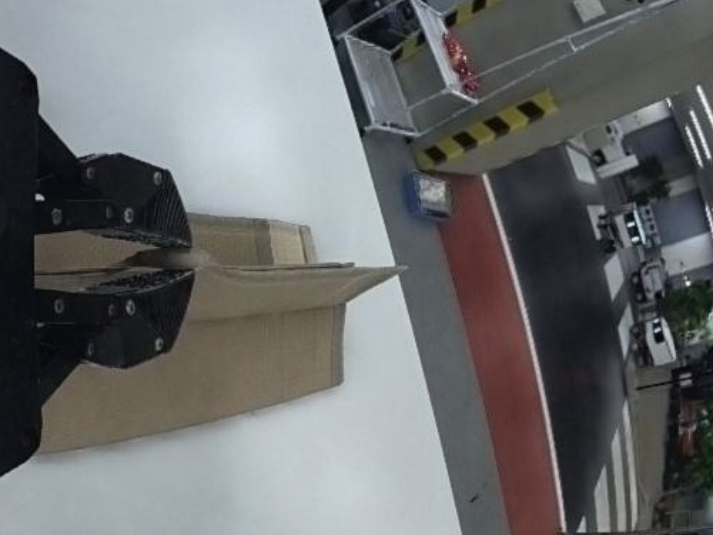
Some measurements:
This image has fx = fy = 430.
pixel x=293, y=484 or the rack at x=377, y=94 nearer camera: Pixel x=293, y=484.
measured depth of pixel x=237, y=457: 31.3 cm.
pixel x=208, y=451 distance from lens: 29.7 cm.
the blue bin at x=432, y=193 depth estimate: 204.9 cm.
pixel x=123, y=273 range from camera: 18.9 cm.
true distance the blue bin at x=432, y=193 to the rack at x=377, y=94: 55.5 cm.
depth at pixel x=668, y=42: 128.1 cm.
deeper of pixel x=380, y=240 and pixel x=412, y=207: Pixel x=412, y=207.
